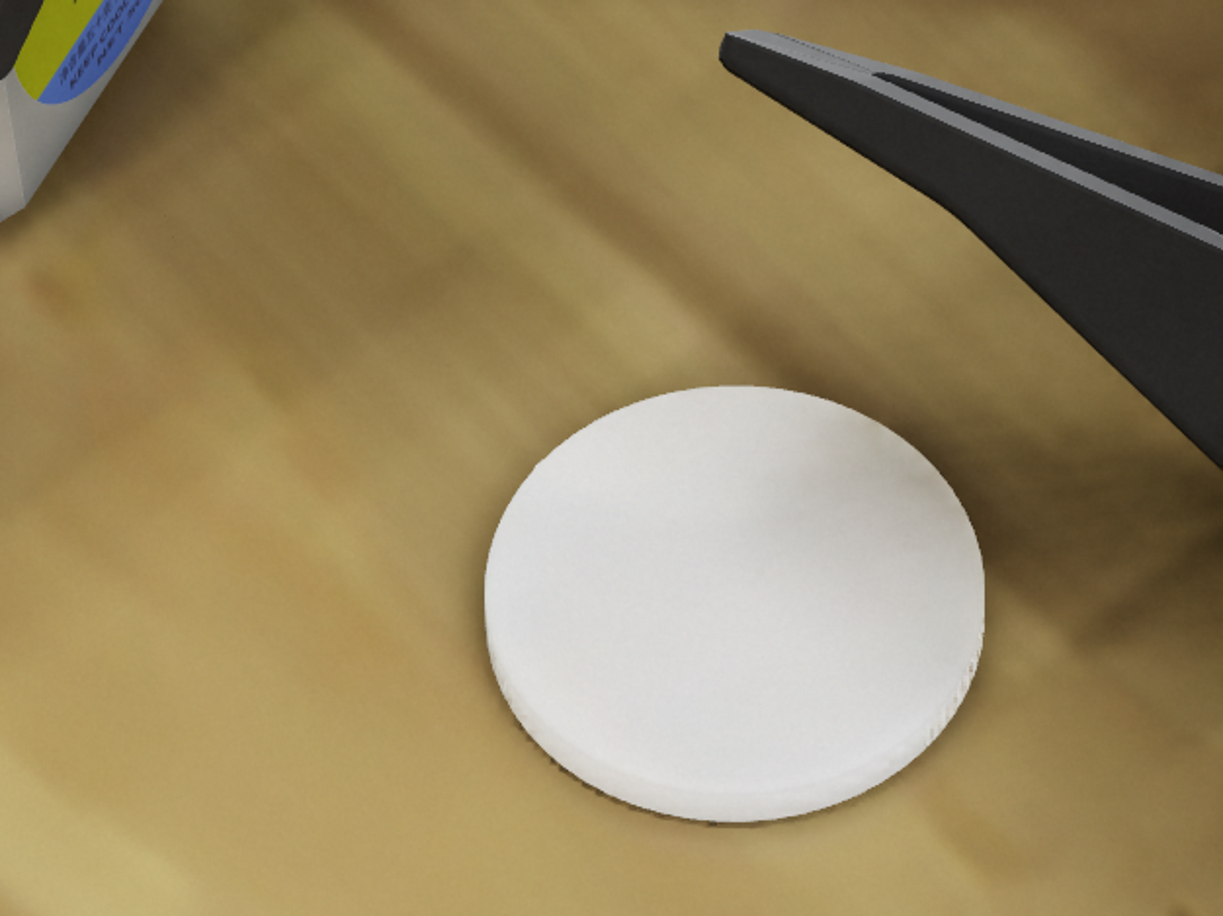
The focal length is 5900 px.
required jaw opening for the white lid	0.05 metres.
